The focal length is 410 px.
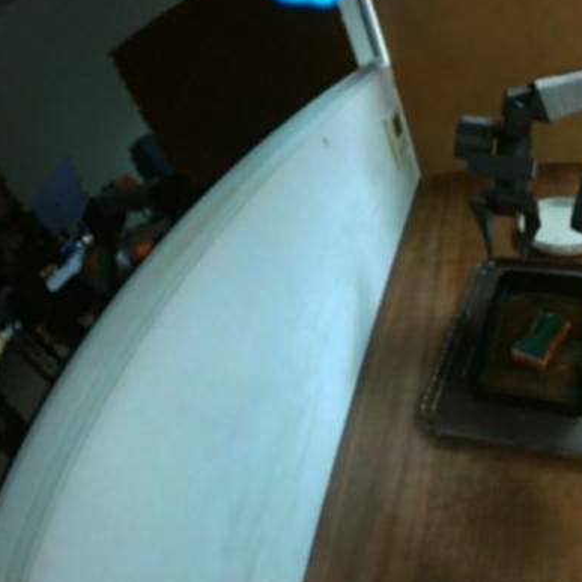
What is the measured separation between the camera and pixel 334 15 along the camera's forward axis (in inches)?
31.31

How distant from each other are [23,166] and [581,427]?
66.0cm

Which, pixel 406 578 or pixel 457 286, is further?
pixel 457 286

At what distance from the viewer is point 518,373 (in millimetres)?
513

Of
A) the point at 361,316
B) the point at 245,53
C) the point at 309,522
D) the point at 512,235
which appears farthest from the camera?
the point at 512,235

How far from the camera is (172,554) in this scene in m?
0.289

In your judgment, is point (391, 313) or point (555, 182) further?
point (555, 182)

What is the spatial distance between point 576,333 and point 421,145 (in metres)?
0.791

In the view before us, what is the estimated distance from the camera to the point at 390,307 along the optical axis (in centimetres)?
76.3

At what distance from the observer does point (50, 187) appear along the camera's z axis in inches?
11.46

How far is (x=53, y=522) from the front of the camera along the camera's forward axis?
0.705ft

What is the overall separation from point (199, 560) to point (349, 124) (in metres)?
0.717

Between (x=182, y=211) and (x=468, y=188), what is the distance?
2.809ft

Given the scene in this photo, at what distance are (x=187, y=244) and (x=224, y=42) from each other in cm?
29.1

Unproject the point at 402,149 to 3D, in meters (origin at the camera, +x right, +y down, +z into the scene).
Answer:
(0.260, -0.367, 0.975)

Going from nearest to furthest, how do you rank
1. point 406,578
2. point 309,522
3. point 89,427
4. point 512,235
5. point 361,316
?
point 89,427 < point 406,578 < point 309,522 < point 361,316 < point 512,235

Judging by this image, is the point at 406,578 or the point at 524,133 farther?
the point at 524,133

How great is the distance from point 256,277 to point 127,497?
0.869 feet

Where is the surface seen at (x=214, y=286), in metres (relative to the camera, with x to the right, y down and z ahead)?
(-0.075, -0.006, 0.398)

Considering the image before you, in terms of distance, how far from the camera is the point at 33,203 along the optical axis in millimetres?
278

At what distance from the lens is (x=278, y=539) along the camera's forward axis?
41.5cm

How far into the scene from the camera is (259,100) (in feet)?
1.805

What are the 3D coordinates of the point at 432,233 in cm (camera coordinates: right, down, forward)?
(32.0, -14.0, 90.6)
